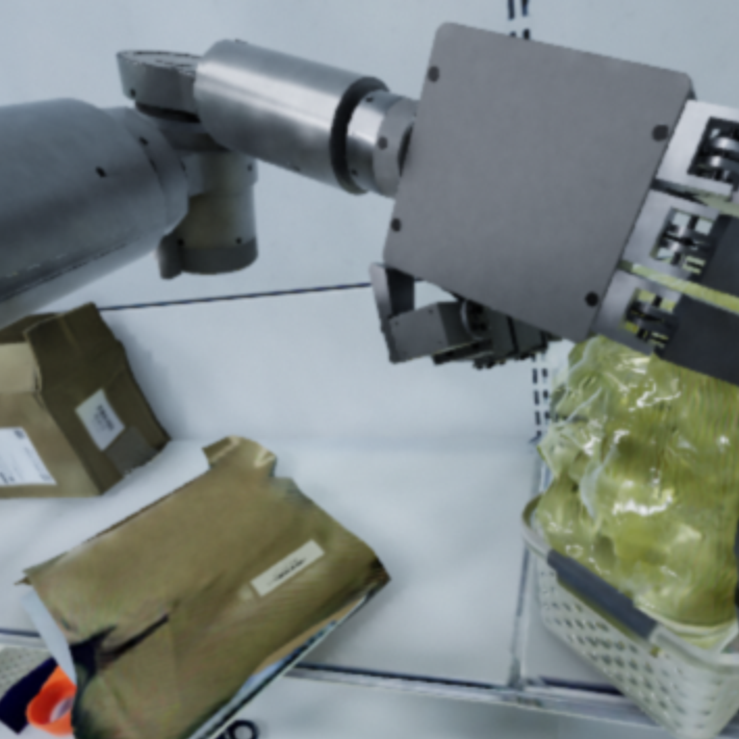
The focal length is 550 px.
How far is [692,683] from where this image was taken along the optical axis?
241 millimetres

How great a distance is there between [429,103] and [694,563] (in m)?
0.244

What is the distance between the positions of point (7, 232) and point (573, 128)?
20.4 centimetres

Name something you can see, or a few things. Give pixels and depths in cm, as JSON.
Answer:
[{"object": "flat brown package", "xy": [250, 563], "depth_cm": 45.8}, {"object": "brown cardboard box", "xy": [69, 404], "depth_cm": 62.6}, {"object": "white plastic basket", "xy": [702, 717], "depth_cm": 25.1}]

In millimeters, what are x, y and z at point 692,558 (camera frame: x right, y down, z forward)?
(161, 94, 244)

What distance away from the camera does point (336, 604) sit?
39.7 centimetres

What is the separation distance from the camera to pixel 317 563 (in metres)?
0.439

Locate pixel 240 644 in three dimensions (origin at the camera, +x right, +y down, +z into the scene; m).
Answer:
(-0.090, 0.198, 0.387)

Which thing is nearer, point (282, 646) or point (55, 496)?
point (282, 646)

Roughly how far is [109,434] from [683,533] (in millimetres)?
618

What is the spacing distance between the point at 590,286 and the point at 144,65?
248 mm

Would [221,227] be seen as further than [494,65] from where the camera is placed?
Yes

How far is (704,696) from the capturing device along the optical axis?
0.789 feet

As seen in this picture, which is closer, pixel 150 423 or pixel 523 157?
pixel 523 157

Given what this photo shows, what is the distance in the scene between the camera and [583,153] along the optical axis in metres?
0.202

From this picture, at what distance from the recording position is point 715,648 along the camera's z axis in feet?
0.865

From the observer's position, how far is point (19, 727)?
897mm

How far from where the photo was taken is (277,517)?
50.1 cm
